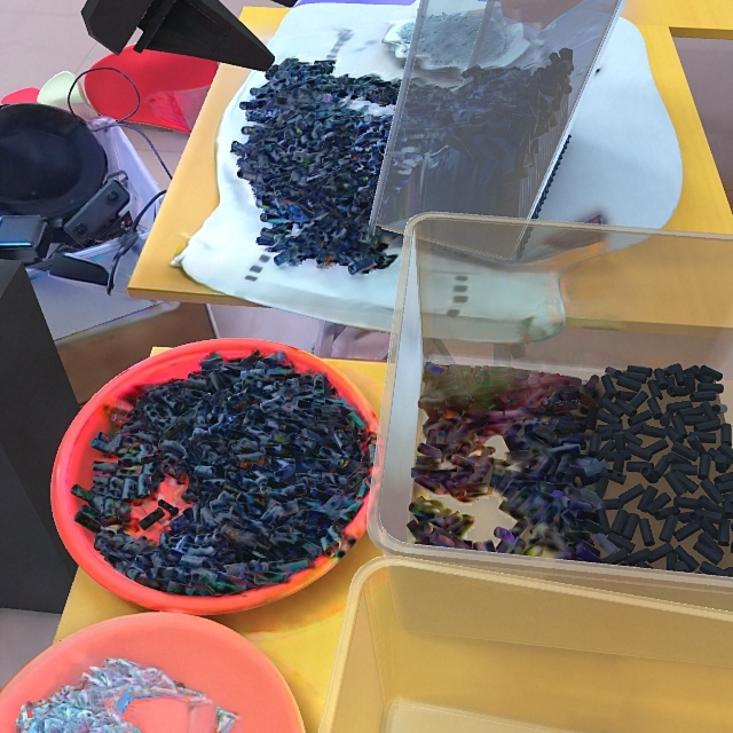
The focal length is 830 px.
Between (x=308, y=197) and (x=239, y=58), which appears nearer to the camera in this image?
(x=239, y=58)

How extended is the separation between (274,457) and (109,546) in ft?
0.419

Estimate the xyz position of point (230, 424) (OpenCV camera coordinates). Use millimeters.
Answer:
(-103, 44, 628)

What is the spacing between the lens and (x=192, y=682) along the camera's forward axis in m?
0.523

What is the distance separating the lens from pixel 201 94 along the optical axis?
1799 mm

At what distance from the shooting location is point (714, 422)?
2.076ft

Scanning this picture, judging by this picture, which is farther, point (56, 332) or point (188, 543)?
point (56, 332)

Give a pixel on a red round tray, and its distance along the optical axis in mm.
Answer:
(79, 439), 627 mm

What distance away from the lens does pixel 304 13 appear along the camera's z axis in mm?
1164

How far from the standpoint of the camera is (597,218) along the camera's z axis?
85.4 centimetres

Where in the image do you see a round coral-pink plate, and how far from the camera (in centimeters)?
(188,640), 52.9 centimeters

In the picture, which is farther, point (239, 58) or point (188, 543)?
point (188, 543)

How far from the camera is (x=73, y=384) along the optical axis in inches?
45.34

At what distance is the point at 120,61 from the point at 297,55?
30.51 inches

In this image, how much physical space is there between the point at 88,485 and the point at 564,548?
0.353 meters

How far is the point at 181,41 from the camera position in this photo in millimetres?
480

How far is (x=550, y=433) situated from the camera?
650 mm

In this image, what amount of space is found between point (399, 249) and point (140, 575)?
0.411 metres

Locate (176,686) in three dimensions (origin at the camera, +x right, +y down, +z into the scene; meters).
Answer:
(-0.119, 0.201, 0.520)
